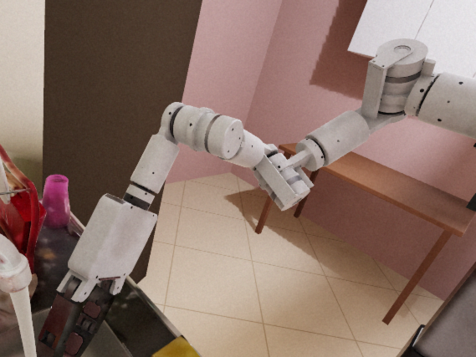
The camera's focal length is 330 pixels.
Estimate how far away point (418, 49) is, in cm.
73.1
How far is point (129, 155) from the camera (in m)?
1.268
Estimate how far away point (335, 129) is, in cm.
80.0
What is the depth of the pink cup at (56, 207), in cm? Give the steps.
Actual span ≈ 13.6 cm
Edges: (56, 174), (56, 227)
Span in the image = 227 − 174 = 53 px
Depth = focal length × actual span / span in the image = 330 × 13.6 / 53 = 84.7 cm
